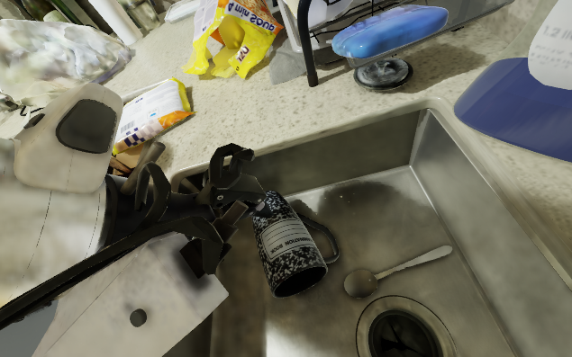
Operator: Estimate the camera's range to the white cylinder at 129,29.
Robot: 797 millimetres
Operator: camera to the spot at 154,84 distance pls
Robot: 583 millimetres
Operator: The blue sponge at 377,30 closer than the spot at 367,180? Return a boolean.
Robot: true
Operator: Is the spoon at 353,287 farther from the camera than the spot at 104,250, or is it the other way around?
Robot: the spoon at 353,287
